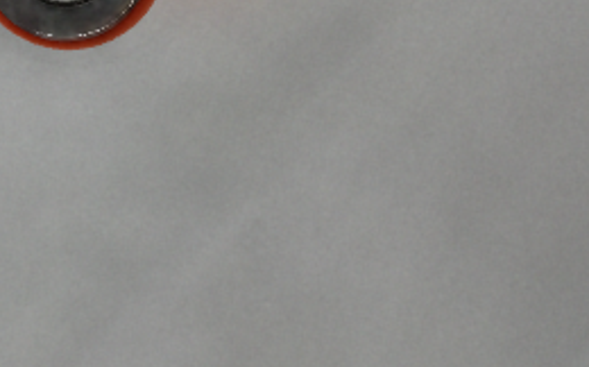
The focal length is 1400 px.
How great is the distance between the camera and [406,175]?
0.45m

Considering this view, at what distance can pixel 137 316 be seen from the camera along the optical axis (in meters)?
0.46

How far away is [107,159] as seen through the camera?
0.48 meters

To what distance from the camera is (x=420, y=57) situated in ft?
1.56

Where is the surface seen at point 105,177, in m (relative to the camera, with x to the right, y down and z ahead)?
(-0.066, -0.002, 0.482)

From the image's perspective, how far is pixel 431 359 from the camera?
0.40m

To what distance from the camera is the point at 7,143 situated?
0.48 meters

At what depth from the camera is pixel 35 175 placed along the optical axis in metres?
0.48

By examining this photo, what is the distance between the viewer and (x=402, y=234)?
1.431ft

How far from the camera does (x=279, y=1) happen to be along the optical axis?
0.50 m
